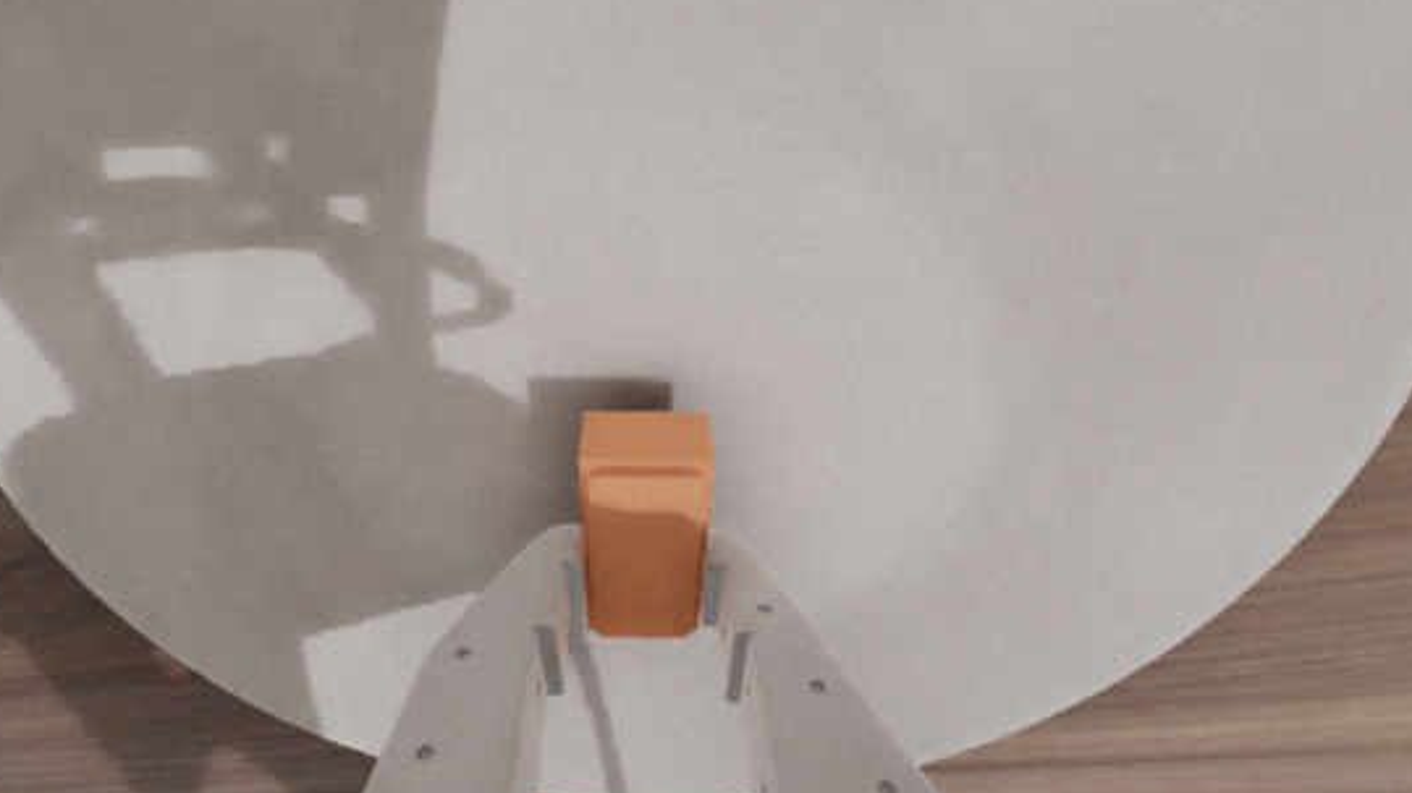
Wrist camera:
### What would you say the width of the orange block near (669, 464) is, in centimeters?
1.6 centimeters

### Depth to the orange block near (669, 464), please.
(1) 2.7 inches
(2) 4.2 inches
1

